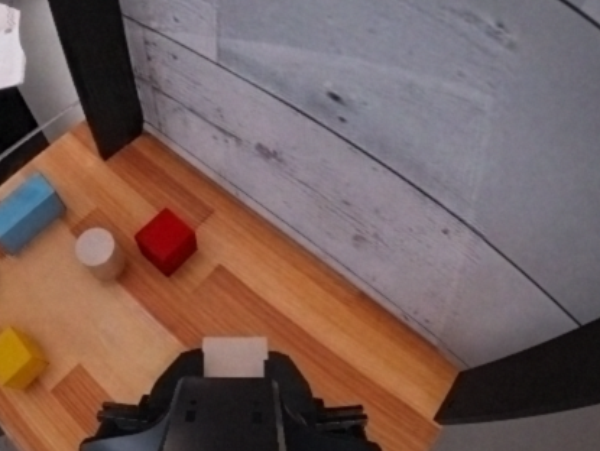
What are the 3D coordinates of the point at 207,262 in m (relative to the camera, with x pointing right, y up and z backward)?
(-0.065, -0.027, -0.271)

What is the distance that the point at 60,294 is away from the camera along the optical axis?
0.782 feet

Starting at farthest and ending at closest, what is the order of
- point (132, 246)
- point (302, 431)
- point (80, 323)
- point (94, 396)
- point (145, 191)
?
point (145, 191) → point (132, 246) → point (80, 323) → point (94, 396) → point (302, 431)

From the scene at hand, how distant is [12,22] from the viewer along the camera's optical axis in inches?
17.20

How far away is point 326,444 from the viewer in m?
0.111

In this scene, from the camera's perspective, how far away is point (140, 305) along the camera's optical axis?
248mm

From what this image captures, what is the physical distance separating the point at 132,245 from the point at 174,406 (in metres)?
0.202

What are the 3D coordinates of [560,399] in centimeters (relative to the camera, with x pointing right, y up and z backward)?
(11.6, -7.7, -13.4)

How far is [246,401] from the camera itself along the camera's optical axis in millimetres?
95

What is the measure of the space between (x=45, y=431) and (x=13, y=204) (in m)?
0.166

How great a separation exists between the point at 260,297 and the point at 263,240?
44 mm

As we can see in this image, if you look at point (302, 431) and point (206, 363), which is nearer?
point (302, 431)

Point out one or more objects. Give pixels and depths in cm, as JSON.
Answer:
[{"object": "yellow block", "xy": [19, 353], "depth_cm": 18.9}, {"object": "blue block", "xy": [3, 218], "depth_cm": 22.5}, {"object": "cylinder", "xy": [103, 266], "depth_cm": 23.0}, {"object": "red block", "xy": [156, 245], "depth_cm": 24.0}]

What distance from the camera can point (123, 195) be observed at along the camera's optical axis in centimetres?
28.4

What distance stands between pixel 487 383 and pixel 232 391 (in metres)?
0.181

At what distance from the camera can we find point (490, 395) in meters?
0.195

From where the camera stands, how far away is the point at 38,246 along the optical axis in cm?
25.1

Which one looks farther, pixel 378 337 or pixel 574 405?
pixel 378 337
